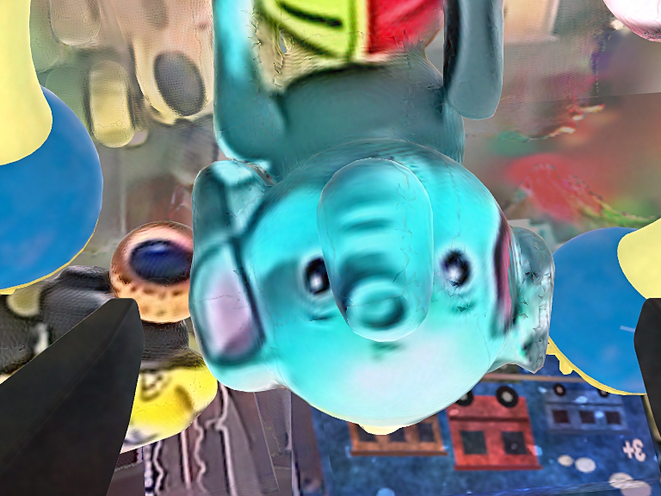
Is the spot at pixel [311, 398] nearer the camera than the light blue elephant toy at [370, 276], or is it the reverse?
The light blue elephant toy at [370, 276]

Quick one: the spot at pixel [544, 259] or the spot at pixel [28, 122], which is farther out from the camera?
The spot at pixel [28, 122]

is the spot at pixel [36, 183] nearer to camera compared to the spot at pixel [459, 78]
No

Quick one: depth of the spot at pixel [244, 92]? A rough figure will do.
~14 cm

